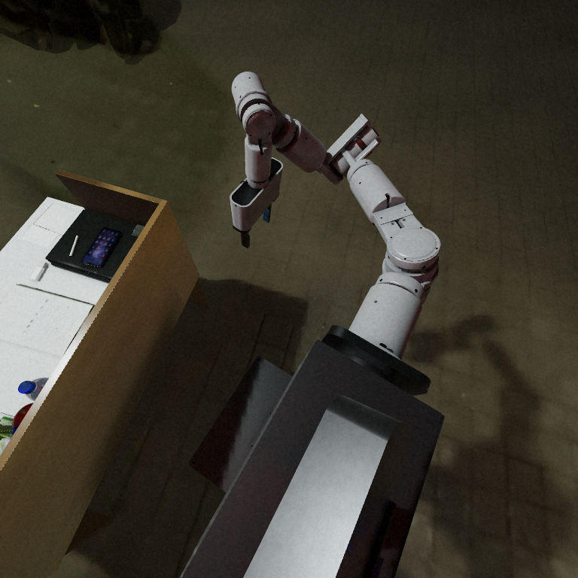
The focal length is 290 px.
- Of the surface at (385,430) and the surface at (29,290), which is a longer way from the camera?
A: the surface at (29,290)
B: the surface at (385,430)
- A
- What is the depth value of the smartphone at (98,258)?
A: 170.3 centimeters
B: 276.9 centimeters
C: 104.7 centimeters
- C
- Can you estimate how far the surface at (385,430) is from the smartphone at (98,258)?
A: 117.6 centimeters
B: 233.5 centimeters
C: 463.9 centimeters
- A
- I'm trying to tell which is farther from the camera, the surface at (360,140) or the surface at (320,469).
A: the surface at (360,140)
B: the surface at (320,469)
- A
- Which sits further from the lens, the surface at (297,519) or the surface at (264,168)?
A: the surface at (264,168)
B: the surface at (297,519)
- A
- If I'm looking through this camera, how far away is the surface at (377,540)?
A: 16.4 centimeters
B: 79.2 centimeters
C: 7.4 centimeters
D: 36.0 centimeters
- A
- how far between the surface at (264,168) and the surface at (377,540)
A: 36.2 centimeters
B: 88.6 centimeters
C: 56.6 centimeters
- C
